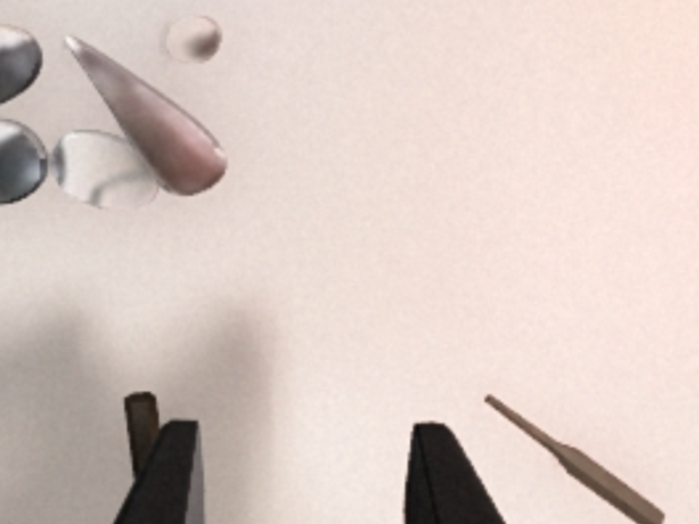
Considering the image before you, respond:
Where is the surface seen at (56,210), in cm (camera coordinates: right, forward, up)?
(-4.1, 14.6, 0.7)

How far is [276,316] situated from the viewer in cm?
15.3

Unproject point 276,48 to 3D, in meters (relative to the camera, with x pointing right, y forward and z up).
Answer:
(-0.010, 0.143, 0.029)

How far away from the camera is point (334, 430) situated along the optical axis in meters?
0.159

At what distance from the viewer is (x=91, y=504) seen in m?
0.158

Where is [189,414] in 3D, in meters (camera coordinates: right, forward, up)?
(-0.023, 0.156, -0.022)

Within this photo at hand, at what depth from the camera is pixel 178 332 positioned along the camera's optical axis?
0.153m

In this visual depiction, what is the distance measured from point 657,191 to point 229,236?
61mm

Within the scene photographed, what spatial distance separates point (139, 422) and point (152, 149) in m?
0.039

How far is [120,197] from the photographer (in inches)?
5.61

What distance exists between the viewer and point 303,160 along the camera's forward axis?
148 mm

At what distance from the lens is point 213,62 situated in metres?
0.143

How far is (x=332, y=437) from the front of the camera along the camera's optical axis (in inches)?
6.26

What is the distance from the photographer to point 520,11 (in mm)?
145
